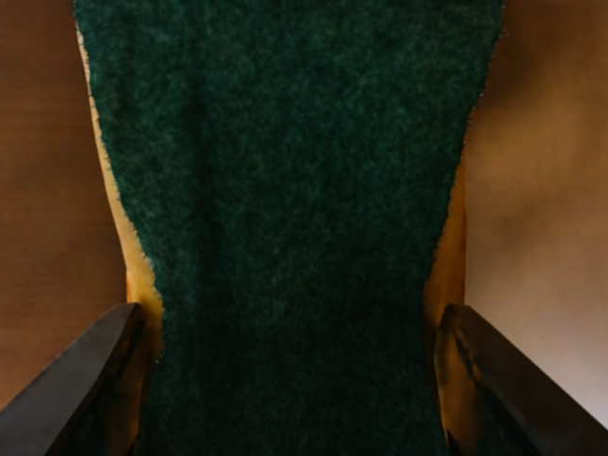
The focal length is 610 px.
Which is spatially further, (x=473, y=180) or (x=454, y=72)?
(x=473, y=180)

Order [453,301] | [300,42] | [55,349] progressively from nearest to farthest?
[300,42] → [453,301] → [55,349]

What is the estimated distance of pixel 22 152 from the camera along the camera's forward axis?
0.12 metres

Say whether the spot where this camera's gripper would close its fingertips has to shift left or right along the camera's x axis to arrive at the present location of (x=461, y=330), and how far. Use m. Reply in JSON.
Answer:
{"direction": "right", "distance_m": 0.022}

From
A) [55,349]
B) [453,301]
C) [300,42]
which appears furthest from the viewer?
[55,349]

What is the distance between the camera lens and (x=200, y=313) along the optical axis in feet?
0.25

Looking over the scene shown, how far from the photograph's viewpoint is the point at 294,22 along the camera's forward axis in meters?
0.07

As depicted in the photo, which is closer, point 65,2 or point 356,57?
point 356,57

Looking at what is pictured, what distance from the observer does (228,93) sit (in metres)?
0.07

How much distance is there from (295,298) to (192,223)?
1.6cm

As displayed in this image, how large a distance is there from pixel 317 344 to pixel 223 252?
1.6 centimetres

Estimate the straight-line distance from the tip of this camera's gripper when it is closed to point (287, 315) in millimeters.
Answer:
18

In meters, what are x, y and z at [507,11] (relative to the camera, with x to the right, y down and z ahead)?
(0.043, -0.045, 0.128)

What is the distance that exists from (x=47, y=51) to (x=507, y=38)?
0.10m

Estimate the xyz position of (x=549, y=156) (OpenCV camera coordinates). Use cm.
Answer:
(5.1, -1.5, 12.8)

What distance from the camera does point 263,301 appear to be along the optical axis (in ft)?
0.25

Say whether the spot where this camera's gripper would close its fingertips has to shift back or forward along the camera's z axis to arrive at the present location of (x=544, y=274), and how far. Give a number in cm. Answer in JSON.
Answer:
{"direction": "forward", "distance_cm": 3.5}

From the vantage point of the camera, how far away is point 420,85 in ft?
0.23

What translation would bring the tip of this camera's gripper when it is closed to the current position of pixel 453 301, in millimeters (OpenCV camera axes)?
(25, -4, 7)

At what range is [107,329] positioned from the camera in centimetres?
7.7

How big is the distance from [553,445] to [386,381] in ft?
0.08

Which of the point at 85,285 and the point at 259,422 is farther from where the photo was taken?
the point at 85,285

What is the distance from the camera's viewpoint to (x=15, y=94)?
0.12 meters

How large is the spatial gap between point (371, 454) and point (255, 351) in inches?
0.75

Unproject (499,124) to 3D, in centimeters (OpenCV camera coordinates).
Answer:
(4.0, -2.1, 12.7)

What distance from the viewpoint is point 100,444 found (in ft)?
0.21
